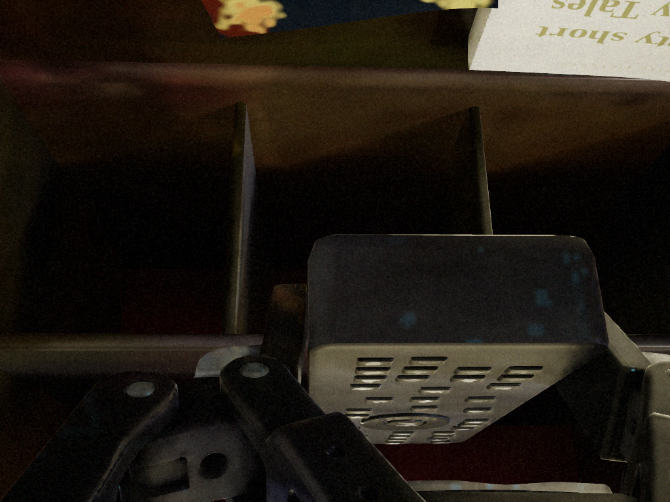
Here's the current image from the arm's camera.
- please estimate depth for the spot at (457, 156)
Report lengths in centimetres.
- 38.5 centimetres.
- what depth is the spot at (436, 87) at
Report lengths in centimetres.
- 34.2 centimetres.
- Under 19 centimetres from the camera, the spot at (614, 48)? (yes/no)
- No.
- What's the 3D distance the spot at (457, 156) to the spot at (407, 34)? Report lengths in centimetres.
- 9.2 centimetres.
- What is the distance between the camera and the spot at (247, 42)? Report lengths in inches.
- 12.5 inches.
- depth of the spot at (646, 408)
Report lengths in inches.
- 4.4 inches.
